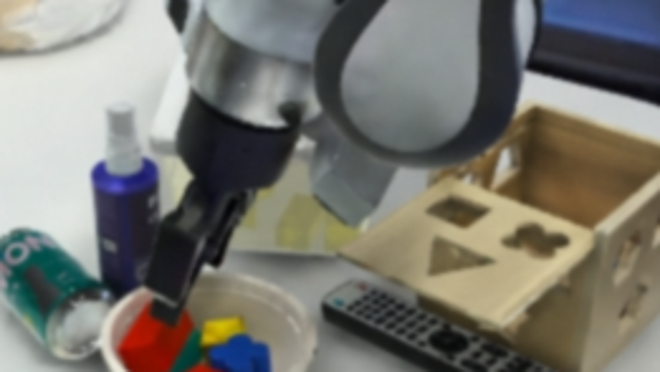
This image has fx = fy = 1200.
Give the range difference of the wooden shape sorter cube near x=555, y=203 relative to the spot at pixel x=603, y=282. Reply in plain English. Along the optical axis, the wooden shape sorter cube near x=555, y=203 is offset behind the spot at pixel x=603, y=282 by 0.154 m.
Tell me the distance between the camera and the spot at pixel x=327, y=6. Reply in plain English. The z-distance from the camera to the spot at pixel x=327, y=6 is 0.670 m.
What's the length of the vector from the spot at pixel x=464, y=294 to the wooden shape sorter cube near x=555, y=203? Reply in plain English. A straight line from the spot at pixel x=464, y=294 to the wooden shape sorter cube near x=555, y=203 would be 0.254 m long.
